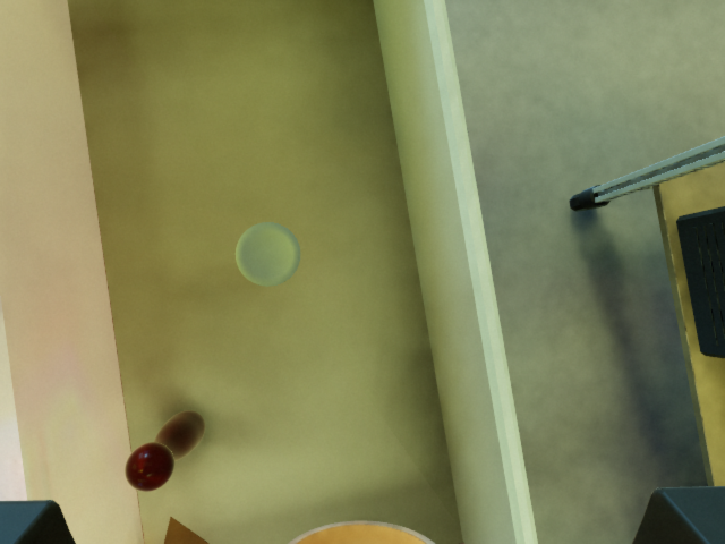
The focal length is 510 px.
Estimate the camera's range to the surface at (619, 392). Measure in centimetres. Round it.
75 cm

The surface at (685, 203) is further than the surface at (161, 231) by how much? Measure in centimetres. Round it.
33 cm

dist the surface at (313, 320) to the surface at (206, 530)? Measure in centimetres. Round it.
12 cm

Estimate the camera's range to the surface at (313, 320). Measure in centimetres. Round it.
27 cm

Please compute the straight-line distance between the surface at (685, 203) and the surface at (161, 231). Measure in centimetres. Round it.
58 cm

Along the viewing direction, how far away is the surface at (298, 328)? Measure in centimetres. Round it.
27 cm

